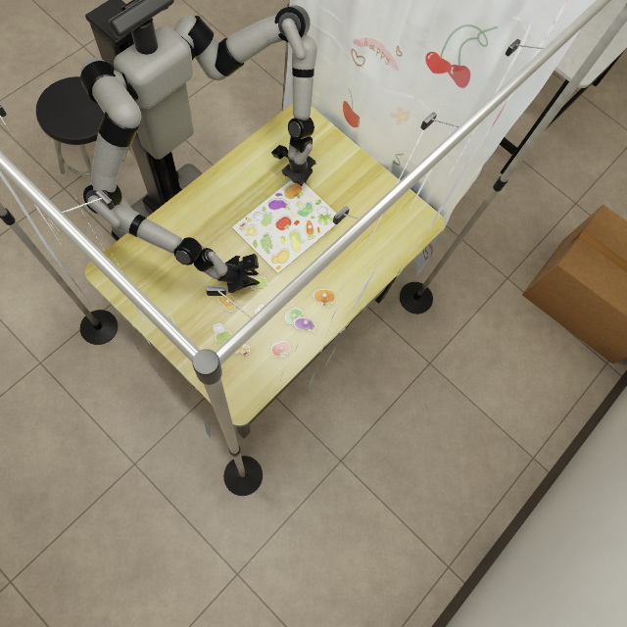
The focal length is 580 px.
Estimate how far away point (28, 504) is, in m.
2.27
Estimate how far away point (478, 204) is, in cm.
291.6
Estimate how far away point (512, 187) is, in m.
2.97
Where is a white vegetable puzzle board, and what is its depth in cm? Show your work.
Pixel: (283, 242)
Endpoints: (254, 250), (318, 196)
Apparent size = √((318 − 254)² + (250 − 196)²) = 84 px
Actual size ≈ 29.6 cm
Distance from the camera = focal length × actual size / apparent size = 580 × 29.6 / 84 = 204.4 cm
